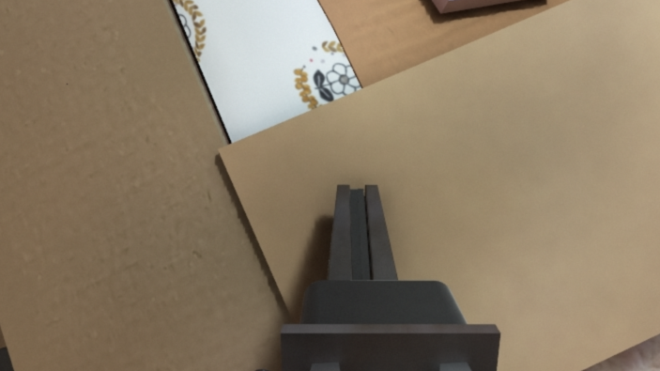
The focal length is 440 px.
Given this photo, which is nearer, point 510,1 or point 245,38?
point 245,38

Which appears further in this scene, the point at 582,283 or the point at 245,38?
the point at 245,38

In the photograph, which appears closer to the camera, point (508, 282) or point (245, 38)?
point (508, 282)

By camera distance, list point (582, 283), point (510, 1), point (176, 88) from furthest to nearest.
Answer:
point (510, 1)
point (176, 88)
point (582, 283)

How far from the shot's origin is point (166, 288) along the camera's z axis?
0.17m

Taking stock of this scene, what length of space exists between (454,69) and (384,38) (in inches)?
1.63

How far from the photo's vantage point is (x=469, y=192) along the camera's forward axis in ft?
0.52

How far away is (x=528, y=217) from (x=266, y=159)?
97 mm

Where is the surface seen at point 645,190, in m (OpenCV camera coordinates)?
(0.114, 0.002, 0.158)

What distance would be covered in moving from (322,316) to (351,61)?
0.15 meters

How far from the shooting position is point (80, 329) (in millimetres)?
173

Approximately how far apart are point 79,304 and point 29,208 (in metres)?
0.04

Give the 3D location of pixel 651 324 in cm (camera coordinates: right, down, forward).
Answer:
(11.0, 4.8, 14.9)

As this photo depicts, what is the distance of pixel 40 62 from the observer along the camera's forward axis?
188 millimetres

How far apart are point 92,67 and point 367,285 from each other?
16.5 cm

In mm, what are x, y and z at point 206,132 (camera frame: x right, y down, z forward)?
(-47, -20, 169)

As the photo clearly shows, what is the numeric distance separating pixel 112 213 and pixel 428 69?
0.14 m

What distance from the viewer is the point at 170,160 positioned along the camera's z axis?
172 millimetres

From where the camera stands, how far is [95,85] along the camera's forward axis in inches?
7.15

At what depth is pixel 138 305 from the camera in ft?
0.56

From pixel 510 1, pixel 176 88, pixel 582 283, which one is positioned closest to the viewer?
pixel 582 283

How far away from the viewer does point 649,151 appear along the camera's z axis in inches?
6.31

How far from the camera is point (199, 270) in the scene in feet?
0.54
